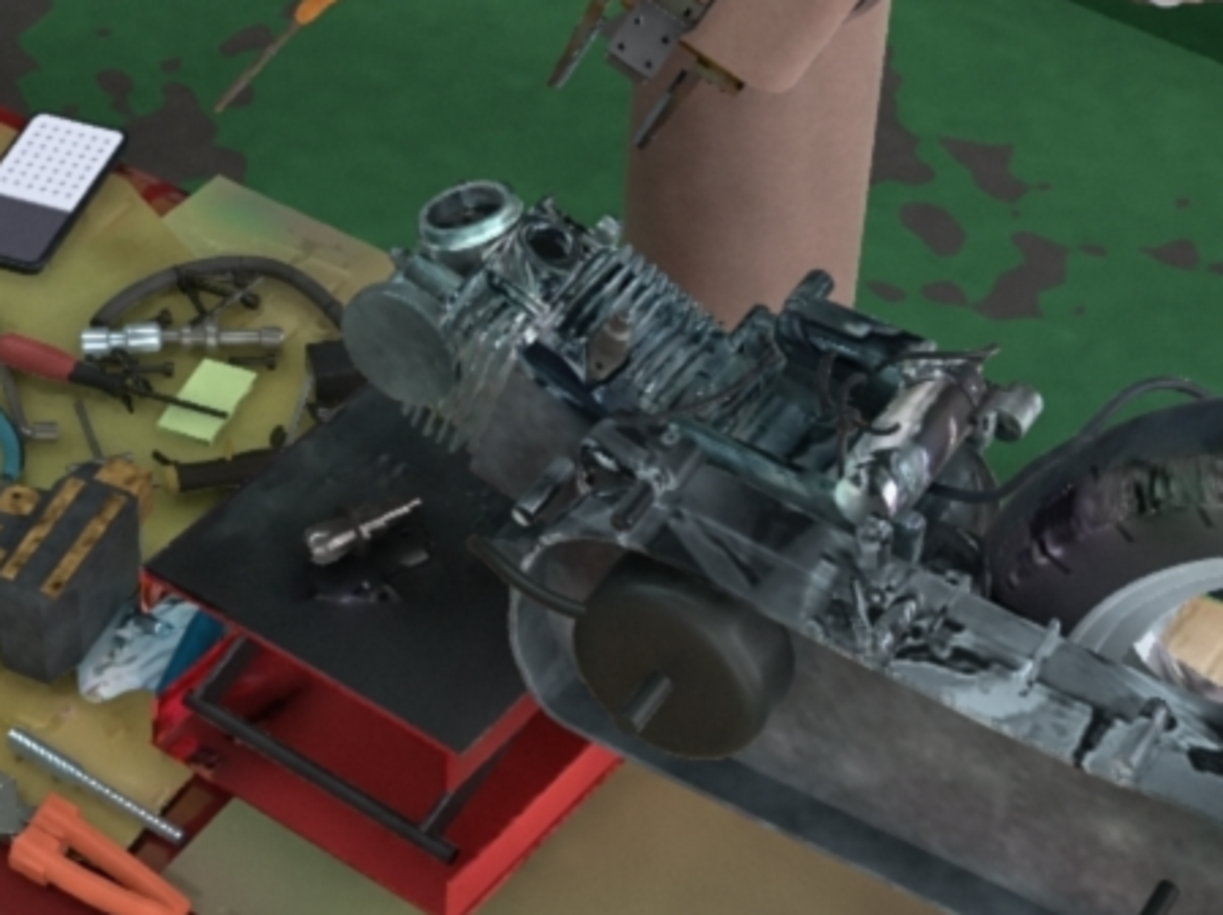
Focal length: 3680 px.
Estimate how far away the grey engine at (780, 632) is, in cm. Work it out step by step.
Actual size ~ 26.6 cm
Edge pixels: (702, 795), (923, 337)
Apparent size = sqrt((923 - 702)**2 + (795 - 337)**2) = 509 px
Depth = focal length * actual size / apparent size = 3680 * 26.6 / 509 = 192.3 cm
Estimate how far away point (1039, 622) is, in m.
1.85
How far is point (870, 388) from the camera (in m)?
1.93
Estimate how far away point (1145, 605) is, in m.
1.83
